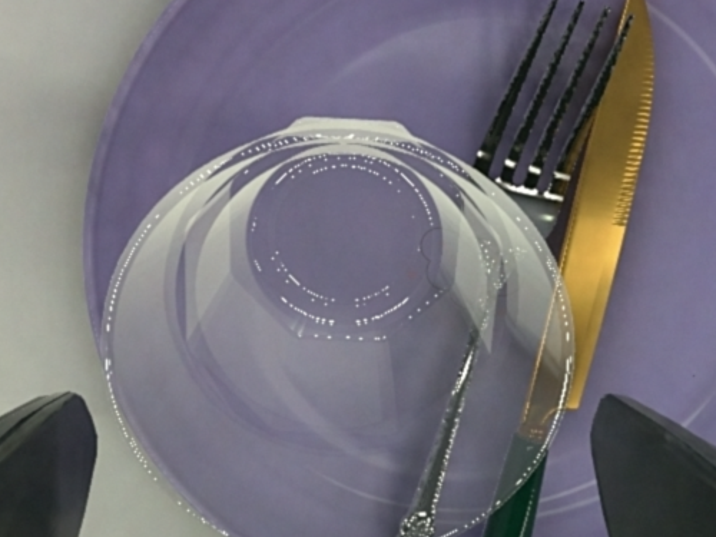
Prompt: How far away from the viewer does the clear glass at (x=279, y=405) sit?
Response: roughly 7.7 inches

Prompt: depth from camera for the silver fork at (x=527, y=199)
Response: roughly 9.0 inches

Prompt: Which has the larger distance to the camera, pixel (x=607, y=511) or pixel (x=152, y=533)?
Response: pixel (x=152, y=533)

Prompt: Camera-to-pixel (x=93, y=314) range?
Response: roughly 8.5 inches

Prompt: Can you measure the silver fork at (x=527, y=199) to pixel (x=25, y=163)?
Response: roughly 5.3 inches

